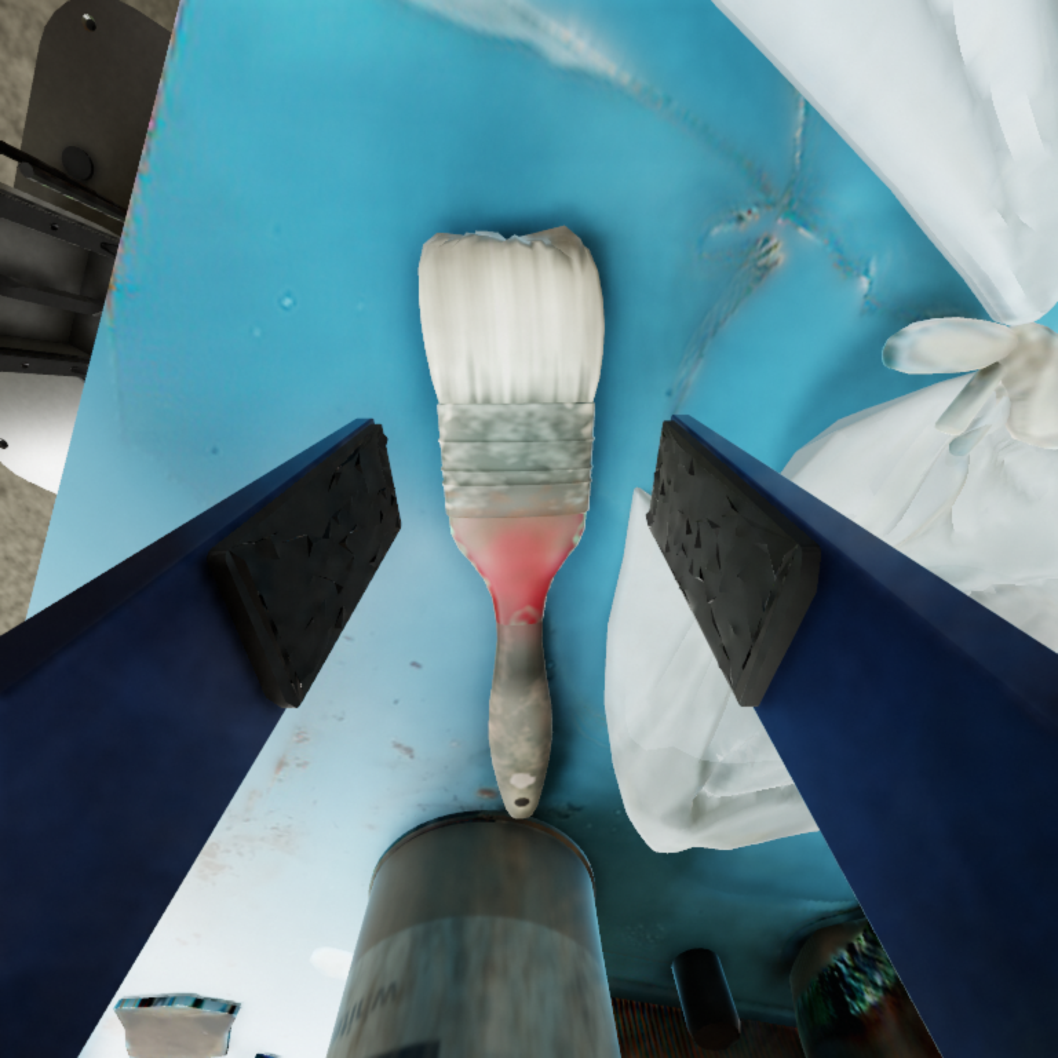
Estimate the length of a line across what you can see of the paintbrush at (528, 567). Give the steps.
True size ≈ 18.2 cm
Edge pixels: (507, 239), (543, 784)
Size in pixels = √((543 - 507)² + (784 - 239)²) = 546 px
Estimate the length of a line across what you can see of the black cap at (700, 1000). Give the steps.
True size ≈ 2.5 cm
Edge pixels: (681, 1007), (729, 991)
Size in pixels = √((729 - 681)² + (1007 - 991)²) = 51 px
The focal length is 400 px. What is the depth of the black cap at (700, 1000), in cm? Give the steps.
Depth = focal length × true size / size in pixels = 400 × 2.5 / 51 = 19.6 cm
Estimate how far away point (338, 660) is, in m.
0.15
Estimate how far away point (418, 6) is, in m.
0.09
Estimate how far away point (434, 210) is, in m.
0.10
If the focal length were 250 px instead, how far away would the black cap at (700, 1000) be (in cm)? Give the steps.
Depth = focal length × true size / size in pixels = 250 × 2.5 / 51 = 12.3 cm
